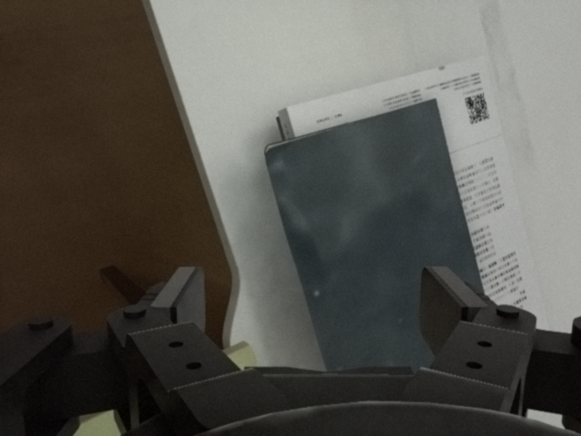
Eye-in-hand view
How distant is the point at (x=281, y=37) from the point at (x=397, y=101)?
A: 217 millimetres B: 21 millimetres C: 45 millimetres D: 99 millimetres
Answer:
D
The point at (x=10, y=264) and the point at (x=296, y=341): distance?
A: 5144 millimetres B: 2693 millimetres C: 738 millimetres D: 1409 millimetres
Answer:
C
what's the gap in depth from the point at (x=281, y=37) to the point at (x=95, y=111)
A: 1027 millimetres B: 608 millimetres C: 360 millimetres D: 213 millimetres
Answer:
B
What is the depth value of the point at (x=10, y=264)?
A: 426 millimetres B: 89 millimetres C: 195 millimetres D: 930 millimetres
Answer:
D
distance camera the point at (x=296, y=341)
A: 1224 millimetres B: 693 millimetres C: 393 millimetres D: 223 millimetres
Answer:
C
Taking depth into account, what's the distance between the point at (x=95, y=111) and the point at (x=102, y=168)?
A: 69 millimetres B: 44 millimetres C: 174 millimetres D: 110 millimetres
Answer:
D
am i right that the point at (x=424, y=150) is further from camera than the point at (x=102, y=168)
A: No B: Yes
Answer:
A
